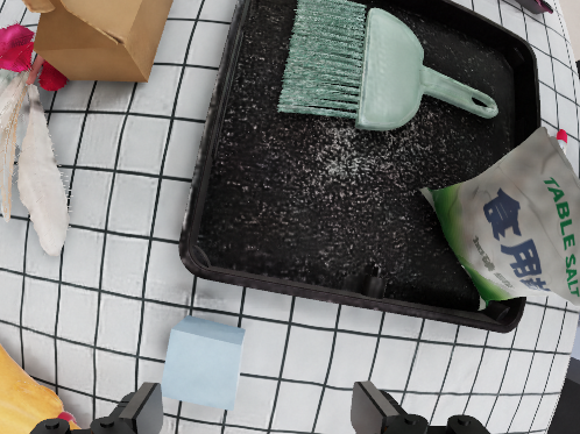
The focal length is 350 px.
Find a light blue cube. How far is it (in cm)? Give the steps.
Pixel: (210, 343)
Endpoints: (166, 355), (240, 368)
Apparent span = sqrt((240 - 166)**2 + (368 - 355)**2) = 75 px
Actual span ~ 4.9 cm
Depth = focal length * actual span / apparent span = 350 * 4.9 / 75 = 22.9 cm
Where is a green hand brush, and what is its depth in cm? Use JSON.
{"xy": [387, 89], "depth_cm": 23.5}
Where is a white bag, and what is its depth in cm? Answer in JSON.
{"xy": [533, 227], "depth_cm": 14.4}
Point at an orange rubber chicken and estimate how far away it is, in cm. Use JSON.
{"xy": [16, 399], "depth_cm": 22.7}
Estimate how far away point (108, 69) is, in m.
0.23
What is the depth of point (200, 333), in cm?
22.5
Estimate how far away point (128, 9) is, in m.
0.18
